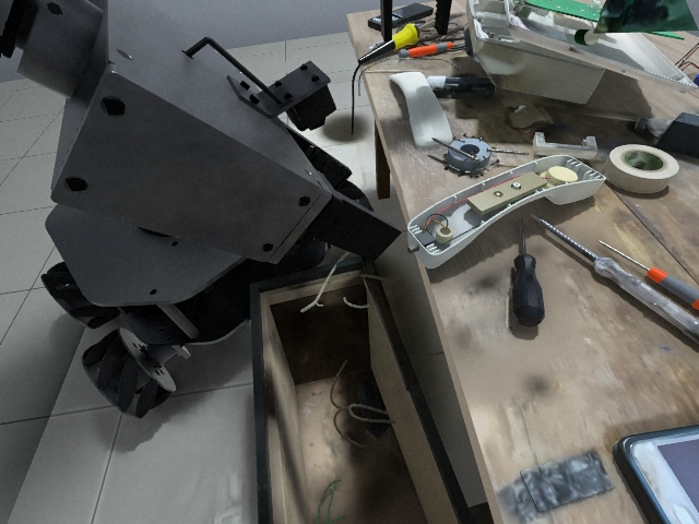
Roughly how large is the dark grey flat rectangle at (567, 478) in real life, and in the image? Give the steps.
True size ≈ 5.0 cm
Edge pixels: (528, 492), (603, 467)
Size in pixels = sqrt((603 - 528)^2 + (492 - 467)^2) = 79 px
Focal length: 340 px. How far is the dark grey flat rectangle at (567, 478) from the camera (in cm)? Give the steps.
Depth = focal length * true size / size in pixels = 340 * 5.0 / 79 = 21.5 cm
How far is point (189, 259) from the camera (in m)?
0.617
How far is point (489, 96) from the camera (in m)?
0.492
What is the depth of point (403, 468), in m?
0.647
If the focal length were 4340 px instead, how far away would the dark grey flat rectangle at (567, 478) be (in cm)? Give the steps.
Depth = focal length * true size / size in pixels = 4340 * 5.0 / 79 = 274.7 cm
